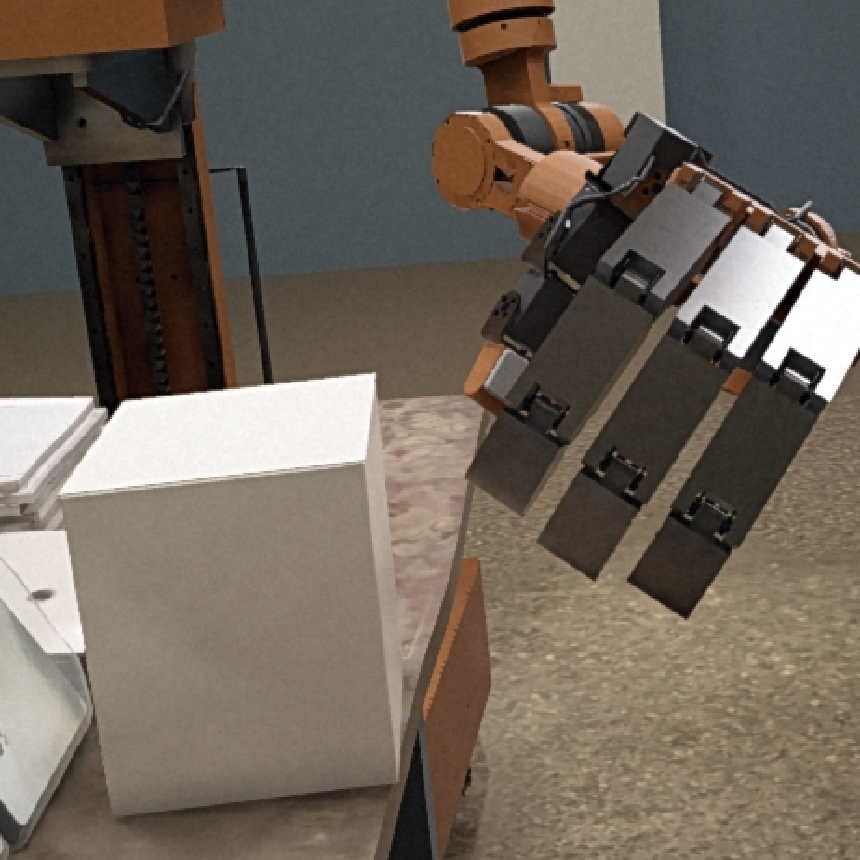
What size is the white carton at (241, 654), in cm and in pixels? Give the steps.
Actual size ≈ 17.7 cm
Opposite edges: (211, 392), (258, 800)
Apparent size = √((258 − 211)² + (800 − 392)²) = 411 px
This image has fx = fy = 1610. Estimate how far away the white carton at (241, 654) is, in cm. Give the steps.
Depth = focal length × actual size / apparent size = 1610 × 17.7 / 411 = 69.3 cm
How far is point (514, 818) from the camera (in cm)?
187.7
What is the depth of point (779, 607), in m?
2.332
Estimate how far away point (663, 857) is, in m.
1.781
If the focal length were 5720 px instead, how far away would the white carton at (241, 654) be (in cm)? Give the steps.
Depth = focal length × actual size / apparent size = 5720 × 17.7 / 411 = 246.3 cm
